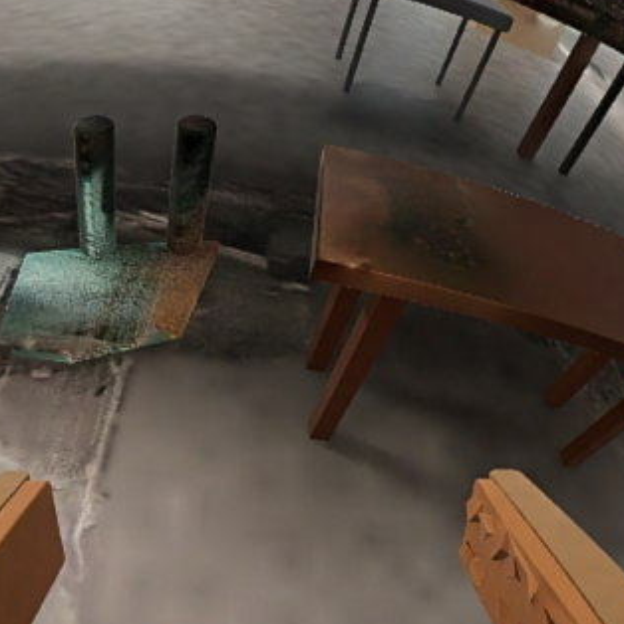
Q: How far into the scene is the teal orange slab at pixel column 66, row 299, counting from the camera?
A: 94.6 centimeters
Q: Can you tell how far the dark cylinder at pixel column 90, row 193 is from the camera?
A: 91.6 centimeters
Q: From where the camera sits, does pixel column 205, row 183 lie nearer than pixel column 376, row 231? Reply YES or NO.
A: NO
Q: Determine whether pixel column 122, row 342 is positioned at a distance of less than 150 centimeters from the camera. Reply YES or NO.
A: YES
Q: How far off is the teal orange slab at pixel column 66, row 299 from pixel column 601, row 583?
A: 101.9 centimeters
Q: Give me the range from the camera to pixel column 601, row 583.
A: 4.1 centimeters
Q: How far does the camera sit from pixel column 78, row 332?
A: 90.3 centimeters
